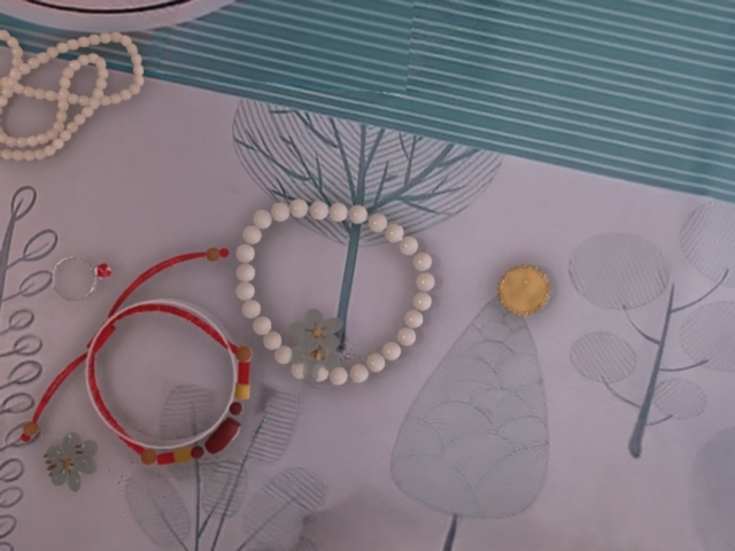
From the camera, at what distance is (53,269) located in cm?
26.5

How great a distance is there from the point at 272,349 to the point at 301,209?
0.056 meters

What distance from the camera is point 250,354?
26.0cm

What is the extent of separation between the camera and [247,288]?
0.260 m

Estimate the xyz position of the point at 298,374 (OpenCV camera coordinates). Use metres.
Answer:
(-0.027, 0.039, 0.262)

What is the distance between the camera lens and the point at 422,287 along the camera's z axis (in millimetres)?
259

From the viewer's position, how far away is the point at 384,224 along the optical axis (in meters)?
0.257

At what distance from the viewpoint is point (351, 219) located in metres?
0.258

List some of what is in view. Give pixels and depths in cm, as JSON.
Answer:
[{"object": "ring", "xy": [100, 273], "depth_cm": 26.0}, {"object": "white pearl bracelet", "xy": [280, 212], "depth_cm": 25.7}, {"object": "gold round disc", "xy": [525, 293], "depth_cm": 25.9}, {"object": "cream bead necklace", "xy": [15, 75], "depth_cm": 25.7}, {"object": "green flower hair clip", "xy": [61, 460], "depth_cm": 26.3}, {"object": "red cord bracelet", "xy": [219, 435], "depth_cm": 25.8}]

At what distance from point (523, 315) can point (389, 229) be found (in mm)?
62

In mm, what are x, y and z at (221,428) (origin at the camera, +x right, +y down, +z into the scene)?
(-56, 59, 259)

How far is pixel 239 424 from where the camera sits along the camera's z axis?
26.1 cm

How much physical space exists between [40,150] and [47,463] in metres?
0.123

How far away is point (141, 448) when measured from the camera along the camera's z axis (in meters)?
0.265
